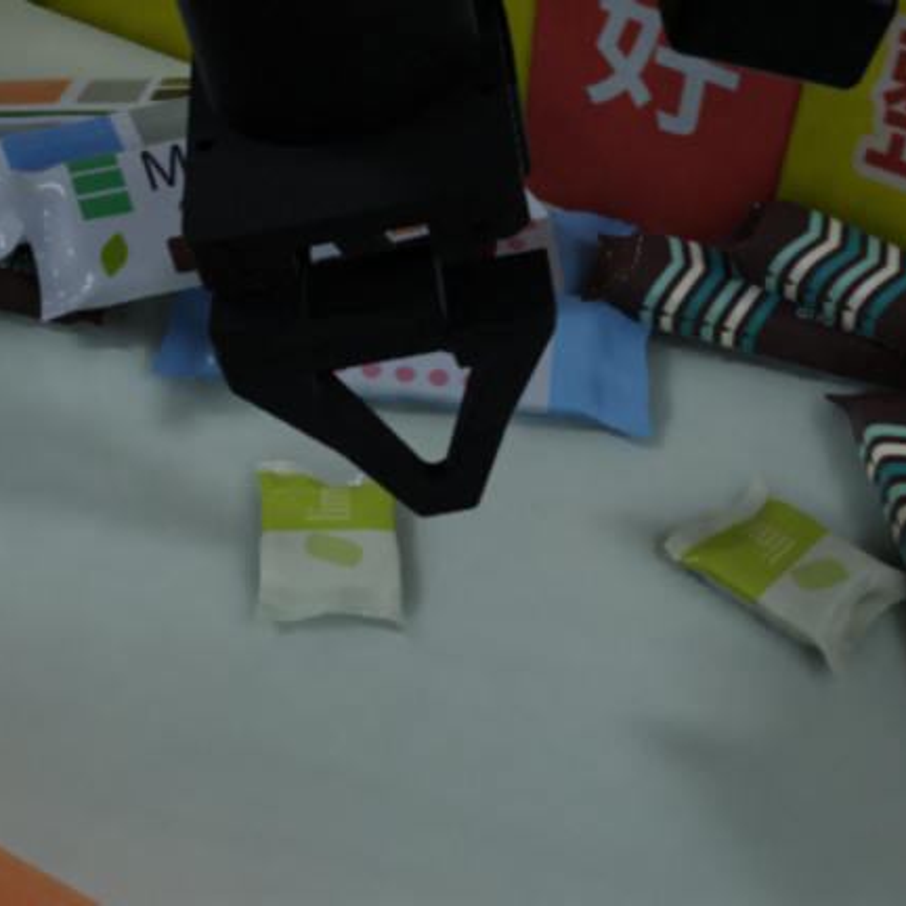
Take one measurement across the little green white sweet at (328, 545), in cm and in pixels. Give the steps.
Actual span: about 3.6 cm
Endpoints: (260, 545), (398, 545)
Span in the image = 398 - 260 = 138 px
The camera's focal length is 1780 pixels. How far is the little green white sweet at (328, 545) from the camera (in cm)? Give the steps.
Depth = focal length * actual span / span in the image = 1780 * 3.6 / 138 = 46.4 cm
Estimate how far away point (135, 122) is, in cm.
54.5
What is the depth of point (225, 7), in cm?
32.8
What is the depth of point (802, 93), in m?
0.522
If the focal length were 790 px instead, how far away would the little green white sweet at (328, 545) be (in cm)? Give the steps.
Depth = focal length * actual span / span in the image = 790 * 3.6 / 138 = 20.6 cm
